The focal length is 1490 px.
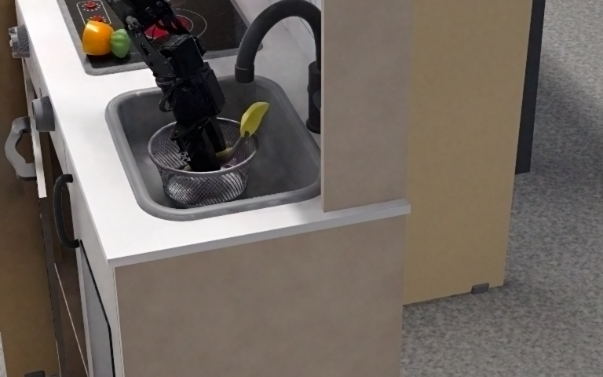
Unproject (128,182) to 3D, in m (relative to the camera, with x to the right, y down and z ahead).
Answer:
(-0.162, -0.006, 1.393)

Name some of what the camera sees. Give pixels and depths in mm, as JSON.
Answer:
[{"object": "oven door", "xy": [34, 171], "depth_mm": 1693}, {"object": "yellow green utensil", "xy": [246, 131], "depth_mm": 1469}, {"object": "grey mesh basket", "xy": [186, 187], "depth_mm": 1447}, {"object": "control knob", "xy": [42, 119], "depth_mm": 1607}, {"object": "orange toy food", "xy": [110, 41], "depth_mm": 1580}]

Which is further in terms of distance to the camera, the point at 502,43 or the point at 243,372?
the point at 502,43

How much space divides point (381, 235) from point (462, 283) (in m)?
0.995

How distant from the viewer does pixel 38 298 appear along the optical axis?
2117 millimetres

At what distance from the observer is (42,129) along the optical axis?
1.617 meters

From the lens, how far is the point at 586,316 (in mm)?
2322

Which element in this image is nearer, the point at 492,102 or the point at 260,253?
the point at 260,253

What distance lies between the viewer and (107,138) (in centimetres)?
146.1

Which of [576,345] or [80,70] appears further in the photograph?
[576,345]

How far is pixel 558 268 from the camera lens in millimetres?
2429

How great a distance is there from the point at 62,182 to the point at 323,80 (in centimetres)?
37.3

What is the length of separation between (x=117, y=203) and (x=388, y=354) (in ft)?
1.019

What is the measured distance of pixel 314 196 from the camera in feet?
4.492

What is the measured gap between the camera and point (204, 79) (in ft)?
4.682

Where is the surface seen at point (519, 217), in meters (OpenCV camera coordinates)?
(0.374, 0.049, 2.555)

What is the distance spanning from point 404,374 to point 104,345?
81.3 cm

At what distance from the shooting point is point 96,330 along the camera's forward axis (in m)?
1.525
